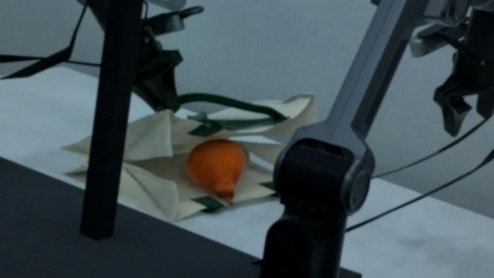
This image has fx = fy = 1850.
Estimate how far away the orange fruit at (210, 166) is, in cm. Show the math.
Actual span: about 8.2 cm
Edges: (186, 159), (241, 175)
Apparent span = sqrt((241 - 186)^2 + (175 - 159)^2) = 57 px
Distance = focal length * actual span / apparent span = 1850 * 8.2 / 57 = 266.1 cm
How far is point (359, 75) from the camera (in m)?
2.084
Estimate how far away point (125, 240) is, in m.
2.210
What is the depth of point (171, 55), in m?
2.677
